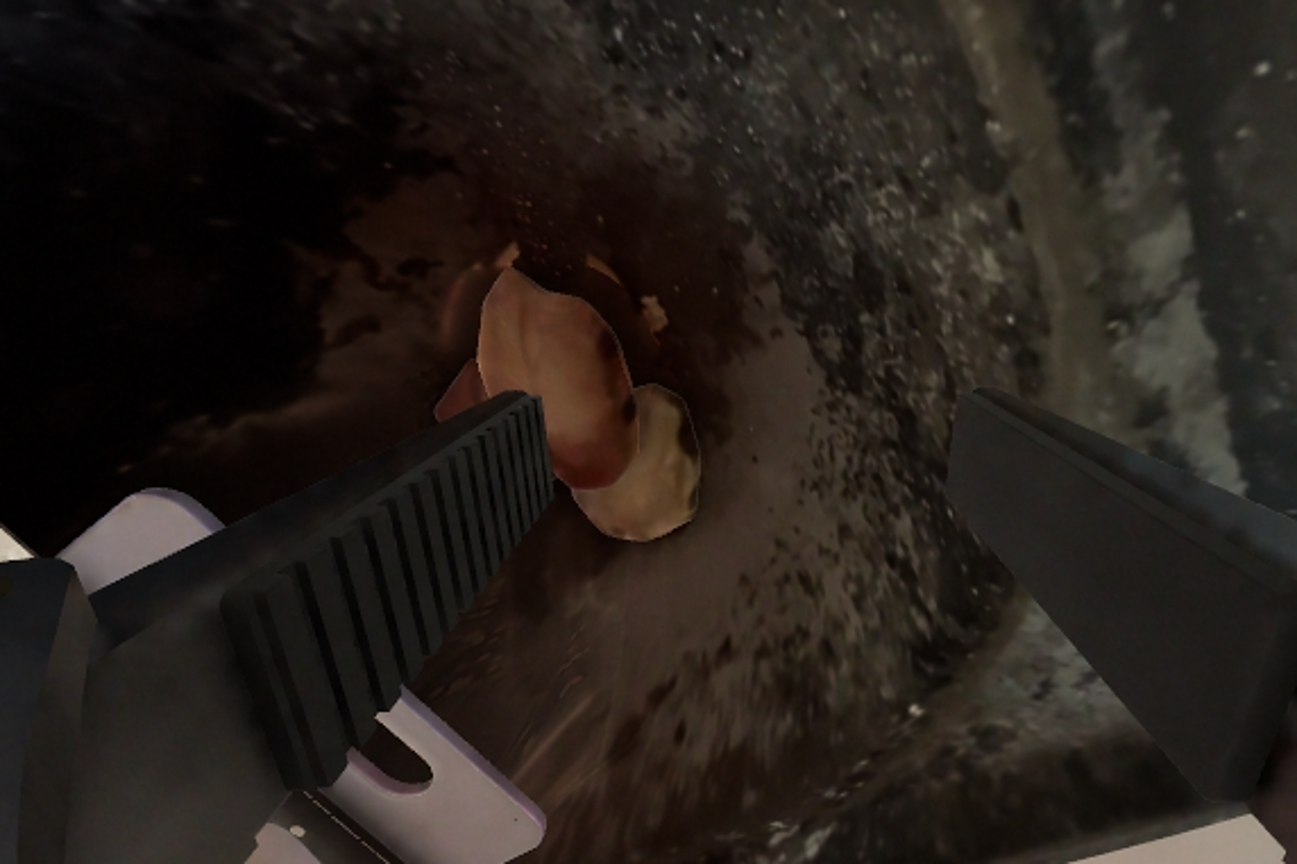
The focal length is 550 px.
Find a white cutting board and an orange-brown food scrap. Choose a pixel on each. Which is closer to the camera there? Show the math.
White cutting board: pixel (438, 812), depth ≈ 23.3 cm
Orange-brown food scrap: pixel (586, 375), depth ≈ 30.7 cm
Depths: 23.3 < 30.7
Closer: white cutting board
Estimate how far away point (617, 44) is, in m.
0.224
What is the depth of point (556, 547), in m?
0.374
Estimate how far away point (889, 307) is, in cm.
22.5
